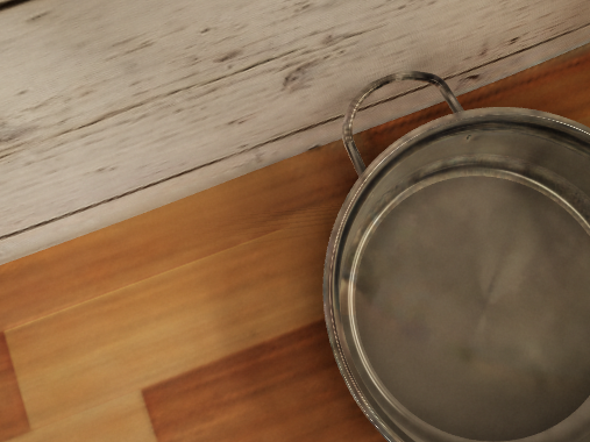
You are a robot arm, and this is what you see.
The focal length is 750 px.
Given 20 inches, is the silver metal pot at (456,256) nearer the camera than that? Yes.
How far into the scene is the surface at (514,436), counting from the camera? Give it in inches. Tell me briefly. Depth: 8.3 inches.
From the camera, how far is the surface at (250,276)? Give it in inches. Tell me briefly. Around 8.7 inches.
I need the actual distance from the silver metal pot at (456,256) to the surface at (196,301), not the on-screen one. Give it in inches. Tell me briefly. About 3.1 inches, straight-line.
Check: the surface at (153,212) nearer than 20 inches to camera? Yes.
Give me the range from the camera to the surface at (196,301). Give it in inches. Answer in a sentence. That's 8.6 inches.
Give me the range from the camera to the surface at (542,115). Give it in inches. Answer in a sentence. It's about 7.9 inches away.
